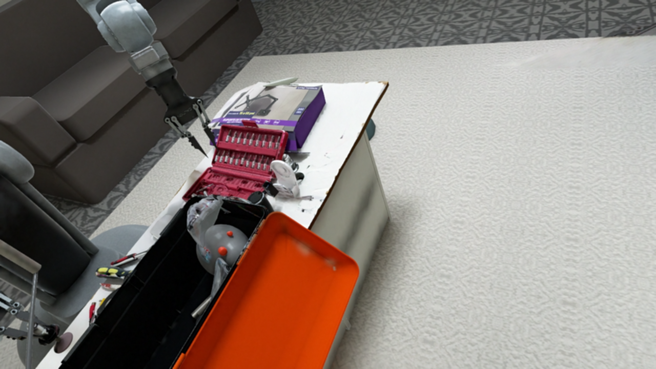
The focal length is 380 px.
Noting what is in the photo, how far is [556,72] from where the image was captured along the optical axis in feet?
5.70

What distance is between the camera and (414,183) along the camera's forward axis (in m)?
1.53

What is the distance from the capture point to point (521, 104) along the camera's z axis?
1.66 m

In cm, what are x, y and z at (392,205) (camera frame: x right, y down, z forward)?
(25.1, 8.3, 148.3)

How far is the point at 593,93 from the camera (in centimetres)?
158.2

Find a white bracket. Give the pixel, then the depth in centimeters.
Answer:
(289,185), 95.2 centimeters

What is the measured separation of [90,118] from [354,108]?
1544 mm

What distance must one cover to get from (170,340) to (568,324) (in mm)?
1007

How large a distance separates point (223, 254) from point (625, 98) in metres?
1.66

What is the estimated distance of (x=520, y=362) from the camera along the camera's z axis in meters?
1.00

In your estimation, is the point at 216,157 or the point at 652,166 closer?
the point at 216,157

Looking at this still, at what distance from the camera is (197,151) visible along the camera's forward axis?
214.9 centimetres

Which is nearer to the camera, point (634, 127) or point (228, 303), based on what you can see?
point (228, 303)

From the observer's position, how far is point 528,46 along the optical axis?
1931 mm

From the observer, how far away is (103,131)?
2.04 meters

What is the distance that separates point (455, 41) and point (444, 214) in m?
1.25

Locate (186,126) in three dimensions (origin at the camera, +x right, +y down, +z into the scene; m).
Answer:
(-0.884, -0.361, 2.381)

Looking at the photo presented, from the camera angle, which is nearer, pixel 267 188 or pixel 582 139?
pixel 267 188
